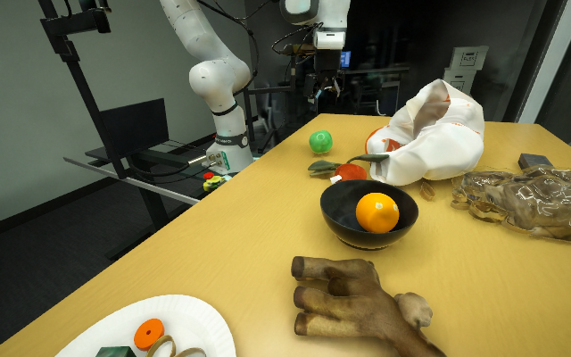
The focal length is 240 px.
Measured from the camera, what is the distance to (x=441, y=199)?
0.540 meters

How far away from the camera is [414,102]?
0.650m

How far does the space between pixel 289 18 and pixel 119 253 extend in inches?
67.83

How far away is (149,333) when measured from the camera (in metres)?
0.307

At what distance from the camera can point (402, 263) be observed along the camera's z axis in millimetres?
389

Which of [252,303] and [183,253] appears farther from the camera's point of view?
[183,253]

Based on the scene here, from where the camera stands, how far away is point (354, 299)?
0.284 meters

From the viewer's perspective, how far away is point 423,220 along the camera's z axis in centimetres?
48.2

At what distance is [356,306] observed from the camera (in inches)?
10.89

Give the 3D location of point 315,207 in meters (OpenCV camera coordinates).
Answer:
(0.069, 0.067, 0.543)

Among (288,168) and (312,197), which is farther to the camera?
(288,168)

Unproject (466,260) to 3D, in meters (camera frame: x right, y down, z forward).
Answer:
(0.297, 0.134, 0.388)

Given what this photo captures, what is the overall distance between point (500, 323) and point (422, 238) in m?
0.156

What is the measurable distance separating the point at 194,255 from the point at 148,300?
105 millimetres

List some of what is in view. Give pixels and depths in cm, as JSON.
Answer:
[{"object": "orange", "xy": [384, 216], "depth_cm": 41.8}, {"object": "brown plush animal", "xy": [351, 281], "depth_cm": 31.3}]

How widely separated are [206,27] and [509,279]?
941 millimetres

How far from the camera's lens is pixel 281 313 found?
328 millimetres

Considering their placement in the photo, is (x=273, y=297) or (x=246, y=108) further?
(x=246, y=108)
